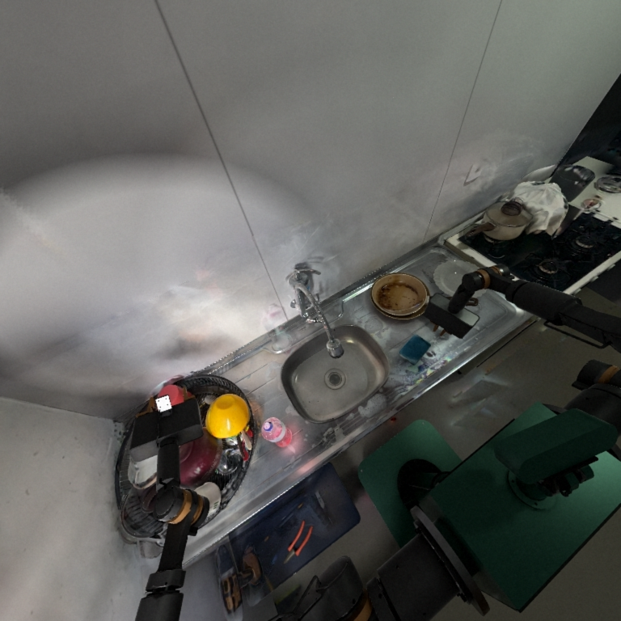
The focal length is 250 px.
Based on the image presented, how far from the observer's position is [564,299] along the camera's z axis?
46.1 centimetres

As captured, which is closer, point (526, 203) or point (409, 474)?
point (526, 203)

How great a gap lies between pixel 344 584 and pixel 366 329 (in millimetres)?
749

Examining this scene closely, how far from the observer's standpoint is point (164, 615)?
362mm

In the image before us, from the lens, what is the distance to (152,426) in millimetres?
569

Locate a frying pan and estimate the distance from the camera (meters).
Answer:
(406,291), 1.110 meters

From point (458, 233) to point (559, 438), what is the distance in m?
1.112

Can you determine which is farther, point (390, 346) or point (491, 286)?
point (390, 346)

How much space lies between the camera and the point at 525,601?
1.226 feet

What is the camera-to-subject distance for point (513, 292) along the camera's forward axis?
1.803ft

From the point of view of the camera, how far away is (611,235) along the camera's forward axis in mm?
1098

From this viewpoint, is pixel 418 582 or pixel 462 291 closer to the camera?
pixel 418 582

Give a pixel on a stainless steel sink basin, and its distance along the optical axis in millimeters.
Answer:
[304,354], 1096 millimeters

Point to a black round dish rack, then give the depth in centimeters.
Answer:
(238, 480), 79.4 centimeters

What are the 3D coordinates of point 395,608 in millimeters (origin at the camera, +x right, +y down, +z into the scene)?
(148, 517, 429)

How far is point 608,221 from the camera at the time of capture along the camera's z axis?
3.744 ft

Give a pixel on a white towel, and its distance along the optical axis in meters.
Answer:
[532,194], 1.049 meters

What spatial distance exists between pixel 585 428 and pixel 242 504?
0.858m

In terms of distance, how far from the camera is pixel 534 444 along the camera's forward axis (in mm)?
354

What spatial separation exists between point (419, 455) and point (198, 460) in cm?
112.8

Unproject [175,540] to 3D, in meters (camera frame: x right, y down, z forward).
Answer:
(-0.237, 0.405, 0.435)

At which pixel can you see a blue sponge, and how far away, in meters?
(413, 354), 0.935 meters

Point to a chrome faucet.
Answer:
[298,289]
